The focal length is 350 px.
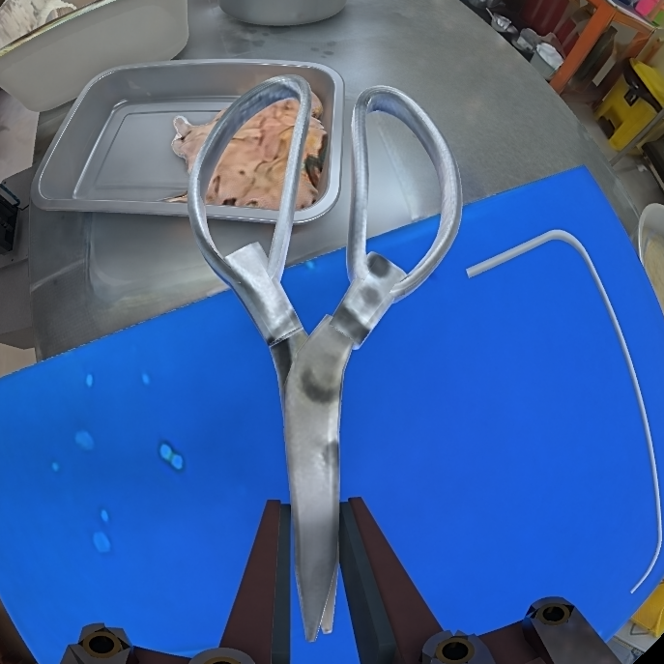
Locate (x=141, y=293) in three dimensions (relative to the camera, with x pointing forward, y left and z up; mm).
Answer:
(279, 169, 31)

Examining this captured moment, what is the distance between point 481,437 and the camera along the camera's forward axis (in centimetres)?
18.8

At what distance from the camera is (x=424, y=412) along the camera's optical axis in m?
0.187

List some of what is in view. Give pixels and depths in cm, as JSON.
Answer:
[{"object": "large off-white tub", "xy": [17, 63], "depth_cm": 19.5}, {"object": "thin grey bent rod", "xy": [479, 267], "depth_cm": 20.9}, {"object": "grey metal tray", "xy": [134, 136], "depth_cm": 30.4}, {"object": "silver kitchen scissors", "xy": [380, 287], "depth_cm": 10.5}]

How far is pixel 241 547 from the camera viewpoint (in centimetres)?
16.1

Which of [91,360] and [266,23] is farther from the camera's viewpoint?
[266,23]

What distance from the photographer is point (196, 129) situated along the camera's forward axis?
0.301 m

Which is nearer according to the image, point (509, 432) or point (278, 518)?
point (278, 518)

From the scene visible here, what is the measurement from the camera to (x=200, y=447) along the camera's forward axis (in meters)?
0.169

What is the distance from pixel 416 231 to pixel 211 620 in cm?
26.6

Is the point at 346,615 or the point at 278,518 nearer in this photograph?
the point at 278,518

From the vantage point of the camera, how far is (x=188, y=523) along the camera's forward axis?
160 millimetres

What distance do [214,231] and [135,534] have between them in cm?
25.4

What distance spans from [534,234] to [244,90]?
0.335m

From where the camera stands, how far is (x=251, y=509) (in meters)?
0.166

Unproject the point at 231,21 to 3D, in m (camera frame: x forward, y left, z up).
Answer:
(0.365, 0.140, 0.466)

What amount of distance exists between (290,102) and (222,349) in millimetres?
278

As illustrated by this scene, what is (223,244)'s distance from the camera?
0.296 meters
